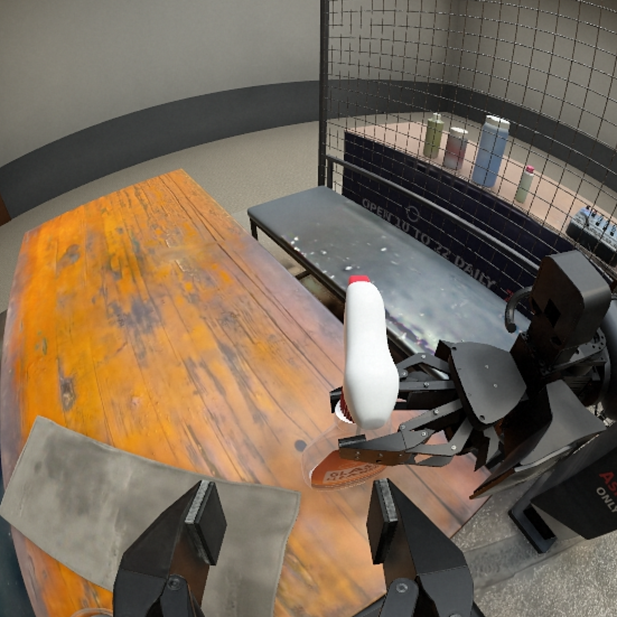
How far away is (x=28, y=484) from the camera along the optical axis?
0.293 meters

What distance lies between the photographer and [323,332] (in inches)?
20.04

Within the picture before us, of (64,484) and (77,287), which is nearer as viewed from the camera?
(64,484)

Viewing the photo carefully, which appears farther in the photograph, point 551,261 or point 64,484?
point 64,484

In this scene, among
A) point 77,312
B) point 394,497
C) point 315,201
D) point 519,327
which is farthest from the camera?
point 315,201

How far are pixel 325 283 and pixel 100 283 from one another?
2.134ft

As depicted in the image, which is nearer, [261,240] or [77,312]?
[77,312]

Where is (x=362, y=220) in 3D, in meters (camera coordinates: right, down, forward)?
(0.204, -0.335, 1.200)

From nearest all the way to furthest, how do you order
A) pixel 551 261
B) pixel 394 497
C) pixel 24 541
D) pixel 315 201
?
1. pixel 394 497
2. pixel 551 261
3. pixel 24 541
4. pixel 315 201

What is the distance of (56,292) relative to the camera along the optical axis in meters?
0.576

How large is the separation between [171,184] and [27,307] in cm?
58.6

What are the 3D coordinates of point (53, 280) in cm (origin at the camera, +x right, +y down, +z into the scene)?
(-60.1, -6.5, 60.6)

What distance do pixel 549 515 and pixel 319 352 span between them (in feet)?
3.171

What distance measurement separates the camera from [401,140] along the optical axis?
120.5cm

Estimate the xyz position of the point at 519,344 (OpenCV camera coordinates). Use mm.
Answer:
(162, 28, 216)

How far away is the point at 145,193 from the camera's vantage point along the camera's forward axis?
897mm

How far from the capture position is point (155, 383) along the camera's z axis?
436mm

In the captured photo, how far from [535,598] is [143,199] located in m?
1.837

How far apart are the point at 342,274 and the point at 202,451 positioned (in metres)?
0.702

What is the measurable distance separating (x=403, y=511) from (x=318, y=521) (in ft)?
0.937

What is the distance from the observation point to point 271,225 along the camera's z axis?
1.173 metres

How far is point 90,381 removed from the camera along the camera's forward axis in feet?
1.411

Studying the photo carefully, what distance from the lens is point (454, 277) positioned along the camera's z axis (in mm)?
970
